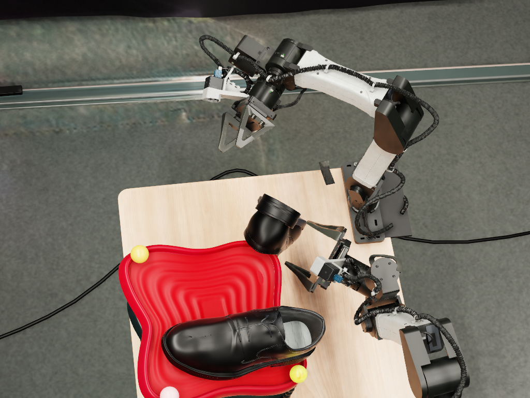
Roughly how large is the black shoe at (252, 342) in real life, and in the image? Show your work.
Physical size ~ 28.5 cm
Edge pixels: (166, 357), (325, 330)
Size in the image = sqrt((325 - 166)**2 + (357 - 330)**2) = 161 px
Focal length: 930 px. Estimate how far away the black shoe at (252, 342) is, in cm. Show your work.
Distance from the camera = focal length * physical size / size in the image = 930 * 28.5 / 161 = 164.6 cm
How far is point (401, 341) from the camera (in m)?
1.642
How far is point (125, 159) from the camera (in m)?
2.862
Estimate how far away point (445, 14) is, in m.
3.200
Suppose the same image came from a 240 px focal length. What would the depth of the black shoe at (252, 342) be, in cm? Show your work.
Distance from the camera = focal length * physical size / size in the image = 240 * 28.5 / 161 = 42.5 cm
